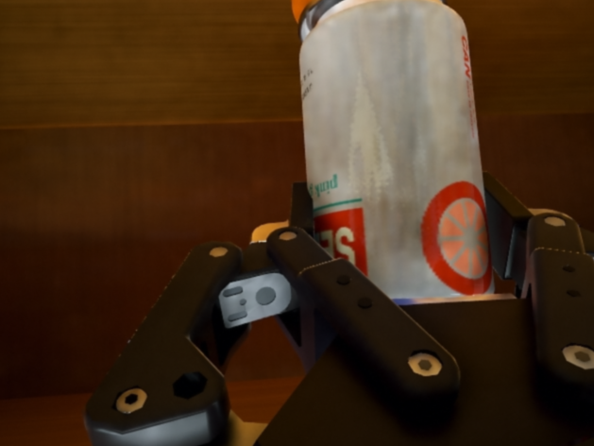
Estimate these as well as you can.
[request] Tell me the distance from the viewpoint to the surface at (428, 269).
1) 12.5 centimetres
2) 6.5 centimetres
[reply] 1) 12.5 centimetres
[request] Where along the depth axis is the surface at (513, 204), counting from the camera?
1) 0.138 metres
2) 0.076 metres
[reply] 1) 0.138 metres
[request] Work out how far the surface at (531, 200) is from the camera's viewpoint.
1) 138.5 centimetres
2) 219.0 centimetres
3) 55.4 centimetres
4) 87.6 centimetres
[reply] 3) 55.4 centimetres
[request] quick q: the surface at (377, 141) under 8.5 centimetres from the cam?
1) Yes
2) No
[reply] 2) No
